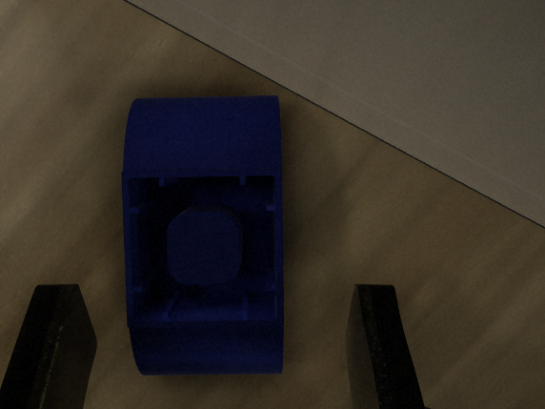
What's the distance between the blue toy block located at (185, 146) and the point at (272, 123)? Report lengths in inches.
0.7
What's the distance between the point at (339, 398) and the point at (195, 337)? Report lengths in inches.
1.8
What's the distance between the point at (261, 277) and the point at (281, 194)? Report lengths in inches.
1.1
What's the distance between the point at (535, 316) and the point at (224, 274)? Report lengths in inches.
3.2
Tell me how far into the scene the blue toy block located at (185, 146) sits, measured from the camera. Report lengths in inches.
4.1
